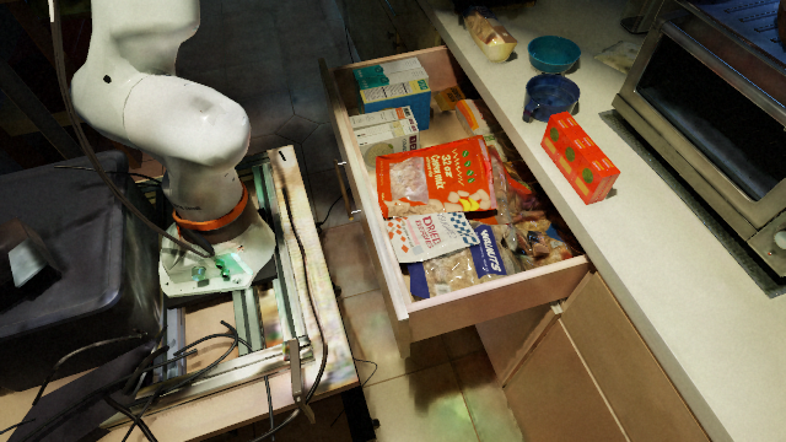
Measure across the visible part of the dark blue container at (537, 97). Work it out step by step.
Physical size ≈ 11.2 cm
Edges: (524, 98), (578, 98)
Size in the image = 578 - 524 = 54 px
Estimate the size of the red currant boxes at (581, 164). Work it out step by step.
Physical size ≈ 16.6 cm
Edges: (547, 125), (607, 193)
Size in the image = sqrt((607 - 547)^2 + (193 - 125)^2) = 91 px
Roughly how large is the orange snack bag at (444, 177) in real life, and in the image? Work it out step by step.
Physical size ≈ 26.2 cm
Edges: (377, 186), (492, 171)
Size in the image = sqrt((492 - 377)^2 + (186 - 171)^2) = 116 px
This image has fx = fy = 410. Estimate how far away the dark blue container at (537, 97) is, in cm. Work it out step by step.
Depth = focal length * physical size / size in the image = 410 * 11.2 / 54 = 85.0 cm
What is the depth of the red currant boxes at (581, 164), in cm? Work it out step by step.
Depth = focal length * physical size / size in the image = 410 * 16.6 / 91 = 74.8 cm
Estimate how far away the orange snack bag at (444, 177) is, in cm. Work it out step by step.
Depth = focal length * physical size / size in the image = 410 * 26.2 / 116 = 92.6 cm
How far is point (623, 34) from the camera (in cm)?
103.7
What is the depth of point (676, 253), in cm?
66.3
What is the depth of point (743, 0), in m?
0.633
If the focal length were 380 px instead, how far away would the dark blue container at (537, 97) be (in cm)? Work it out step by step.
Depth = focal length * physical size / size in the image = 380 * 11.2 / 54 = 78.8 cm
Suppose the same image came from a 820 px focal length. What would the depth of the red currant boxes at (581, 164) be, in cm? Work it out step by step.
Depth = focal length * physical size / size in the image = 820 * 16.6 / 91 = 149.6 cm
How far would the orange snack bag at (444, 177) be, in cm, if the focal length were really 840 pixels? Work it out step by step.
Depth = focal length * physical size / size in the image = 840 * 26.2 / 116 = 189.7 cm
